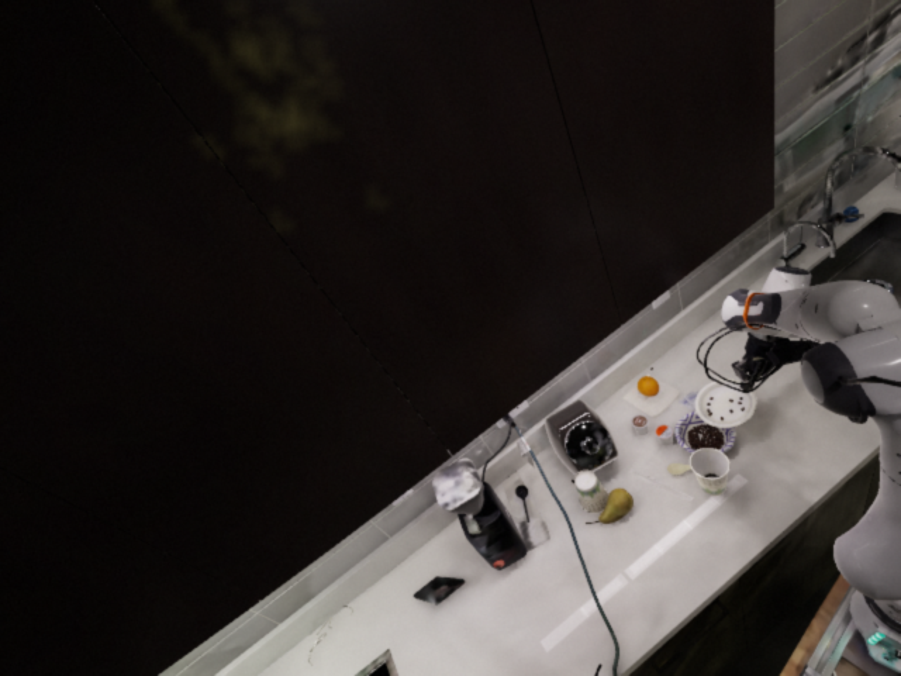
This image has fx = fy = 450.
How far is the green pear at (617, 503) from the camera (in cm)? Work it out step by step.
Real size ≈ 11.5 cm
Opposite edges: (599, 522), (629, 492)
Apparent size = √((629 - 599)² + (522 - 492)²) = 42 px
Depth = focal length × real size / apparent size = 450 × 11.5 / 42 = 123.2 cm
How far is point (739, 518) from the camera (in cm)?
112.6
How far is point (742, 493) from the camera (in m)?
1.162
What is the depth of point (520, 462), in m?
1.481
